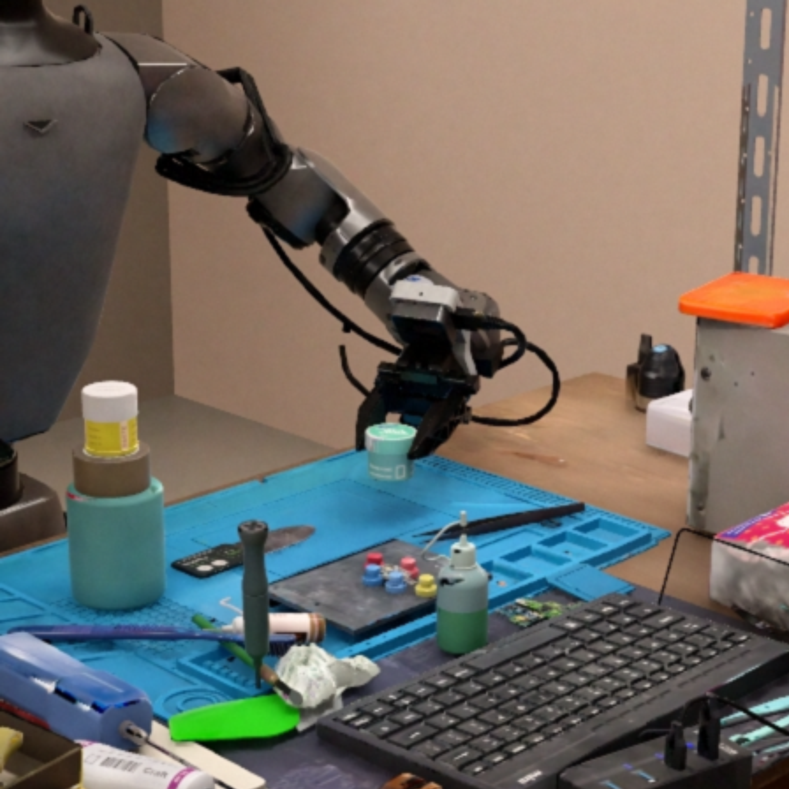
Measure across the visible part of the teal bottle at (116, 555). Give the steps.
Physical size ≈ 7.6 cm
Edge pixels: (114, 498), (119, 610)
Apparent size = √((119 − 114)² + (610 − 498)²) = 112 px
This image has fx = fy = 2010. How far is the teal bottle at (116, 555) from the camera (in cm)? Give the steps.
Distance = focal length × physical size ÷ apparent size = 2010 × 7.6 ÷ 112 = 136.4 cm
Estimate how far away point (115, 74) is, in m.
1.404
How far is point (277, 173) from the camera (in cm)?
153.9
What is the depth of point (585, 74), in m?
3.292
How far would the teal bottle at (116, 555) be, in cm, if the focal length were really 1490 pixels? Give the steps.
Distance = focal length × physical size ÷ apparent size = 1490 × 7.6 ÷ 112 = 101.1 cm
